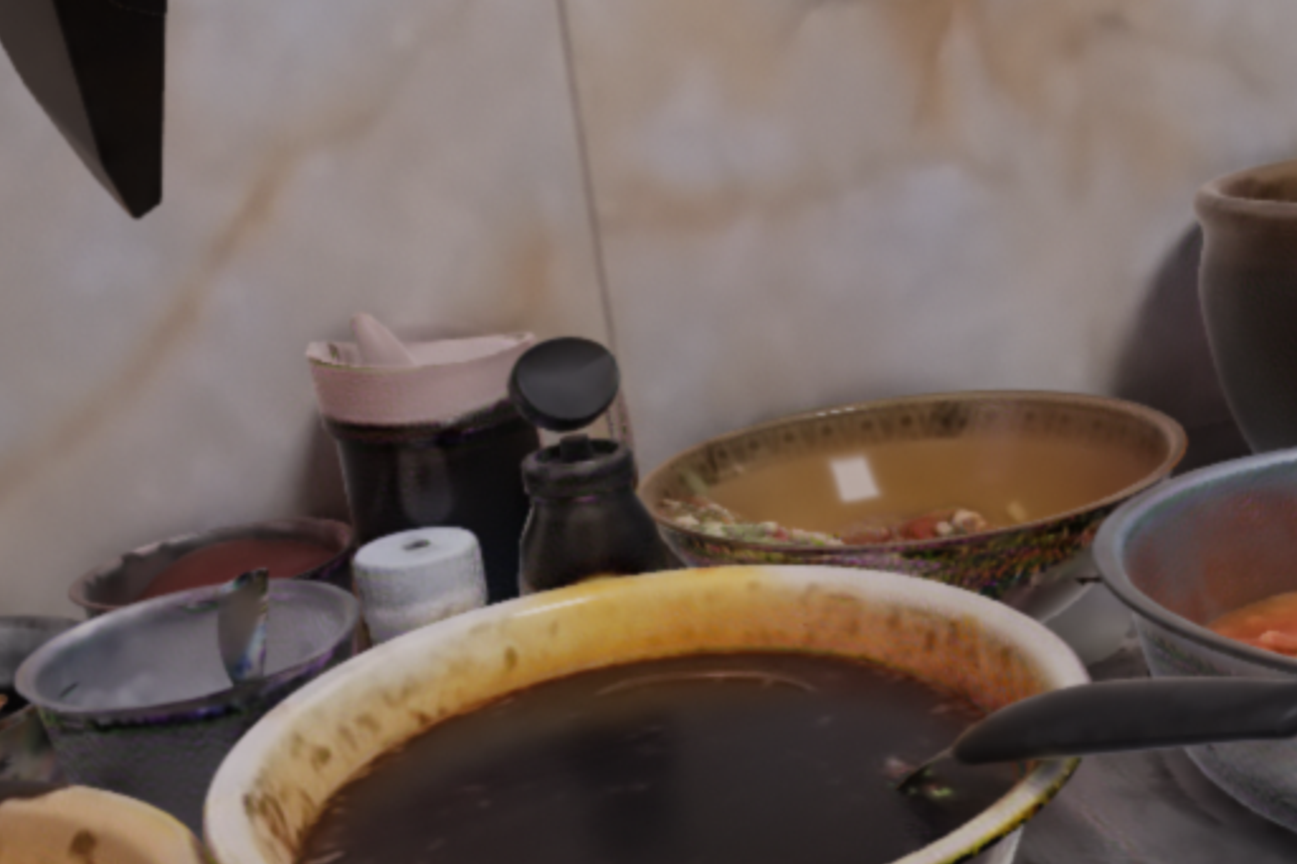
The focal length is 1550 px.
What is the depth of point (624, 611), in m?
0.51
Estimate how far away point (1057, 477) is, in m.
0.66
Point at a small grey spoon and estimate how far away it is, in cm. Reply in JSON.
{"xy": [249, 637], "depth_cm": 43.7}
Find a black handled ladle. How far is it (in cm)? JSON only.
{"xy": [1103, 725], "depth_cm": 32.2}
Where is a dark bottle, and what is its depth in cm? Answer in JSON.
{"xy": [566, 548], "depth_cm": 52.0}
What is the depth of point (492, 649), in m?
0.50
